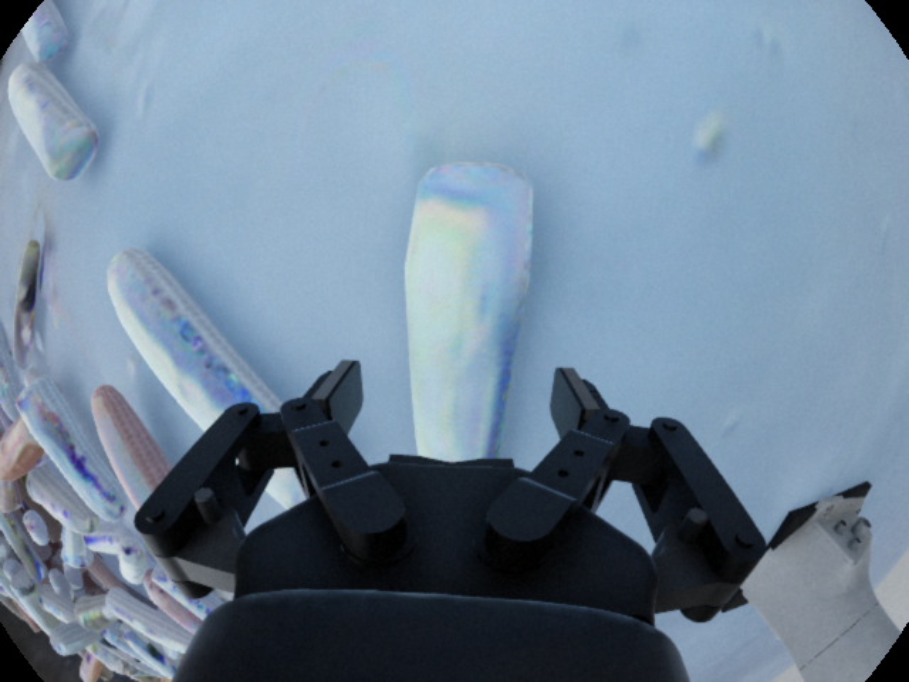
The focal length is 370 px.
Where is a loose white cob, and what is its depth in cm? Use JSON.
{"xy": [453, 291], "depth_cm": 12.8}
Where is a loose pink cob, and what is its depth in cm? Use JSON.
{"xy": [128, 453], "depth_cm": 17.0}
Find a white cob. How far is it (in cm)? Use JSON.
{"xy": [70, 445], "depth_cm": 18.6}
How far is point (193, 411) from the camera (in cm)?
15.5
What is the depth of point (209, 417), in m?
0.155
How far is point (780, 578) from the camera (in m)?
0.216
